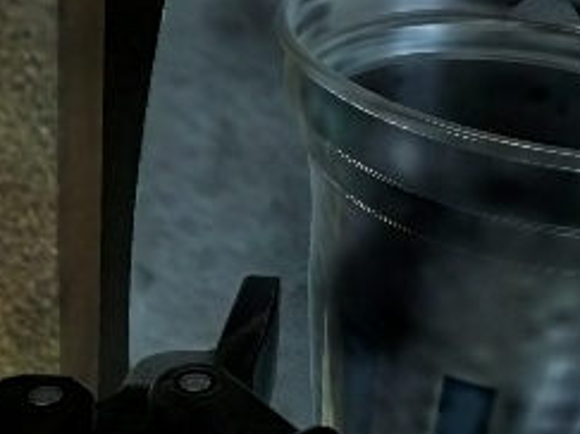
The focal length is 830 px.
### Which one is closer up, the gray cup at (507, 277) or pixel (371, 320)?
The gray cup at (507, 277)

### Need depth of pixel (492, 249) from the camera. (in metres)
0.110 m

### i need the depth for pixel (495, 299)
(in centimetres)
11.7 cm

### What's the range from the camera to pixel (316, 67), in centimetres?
11.6 cm

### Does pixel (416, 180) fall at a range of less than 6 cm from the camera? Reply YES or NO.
NO

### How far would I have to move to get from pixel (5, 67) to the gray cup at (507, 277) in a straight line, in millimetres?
185 mm

